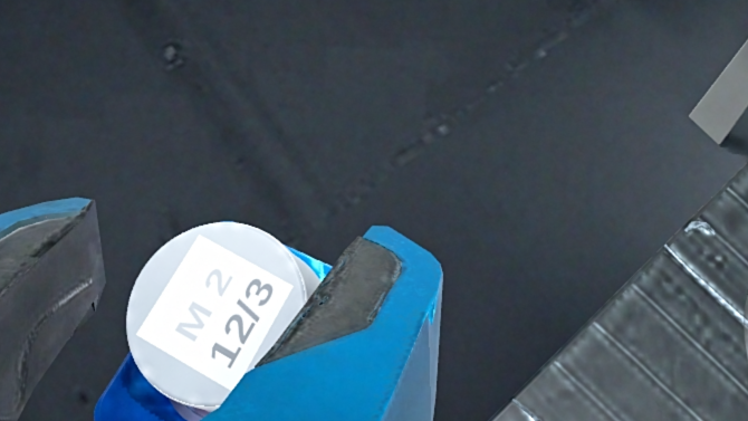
The point at (15, 126) is positioned to the gripper's left.
Along where the gripper points, the separation between its tips and the point at (15, 126) is 0.187 meters.
